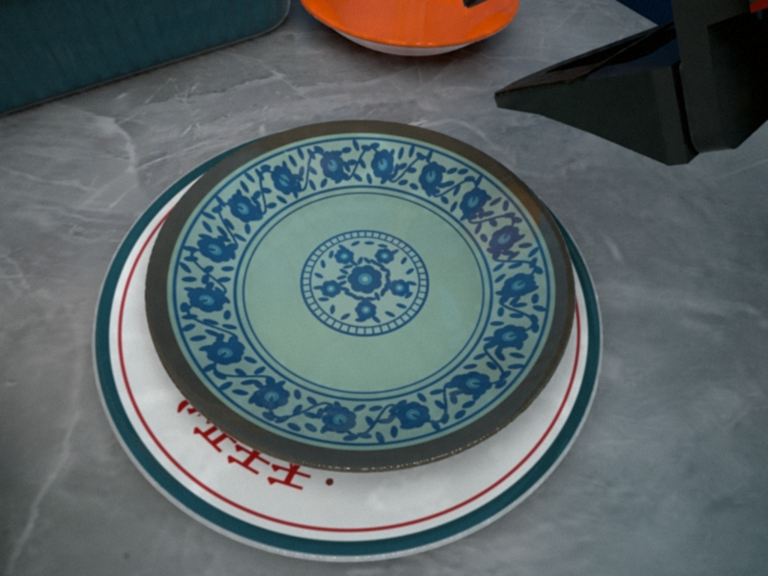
[INFO] the blue green patterned plate located at (337, 322) physical width (millimeters): 143
